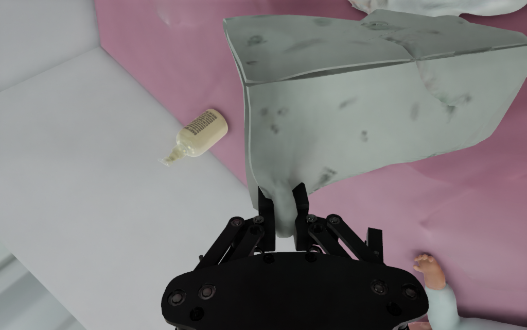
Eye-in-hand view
Q1. Planning a pinch grasp on the cream pump bottle seen at 200,133: how wide is it? (in centimetres)
A1. about 7.3 centimetres

Q2. how long the cream pump bottle seen at 200,133 is? (in centimetres)
A2. about 11.8 centimetres

Q3. Which one is closer to the lens, the cream pump bottle seen at 200,133 or the pale printed baby garment seen at 393,86, in this image?
A3. the pale printed baby garment

